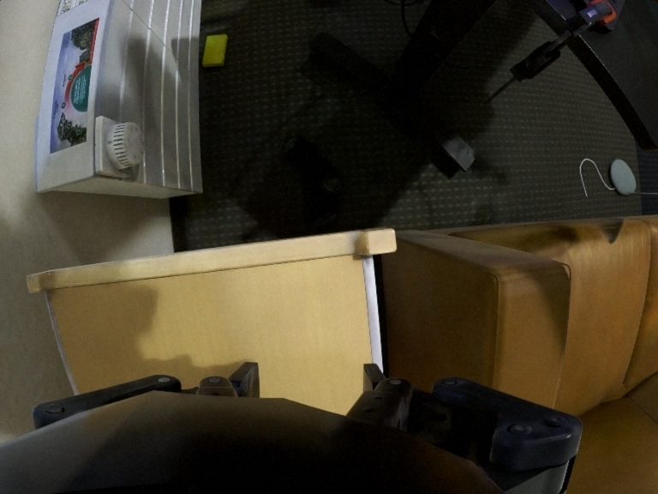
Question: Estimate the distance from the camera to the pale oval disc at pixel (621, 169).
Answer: 94.9 cm.

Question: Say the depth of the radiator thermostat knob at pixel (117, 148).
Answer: 34.8 cm.

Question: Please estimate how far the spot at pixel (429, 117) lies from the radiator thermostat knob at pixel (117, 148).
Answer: 81.2 cm.

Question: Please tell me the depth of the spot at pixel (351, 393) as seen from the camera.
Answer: 28.2 cm.

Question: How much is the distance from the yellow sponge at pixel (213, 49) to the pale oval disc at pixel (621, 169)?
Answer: 163.3 cm.

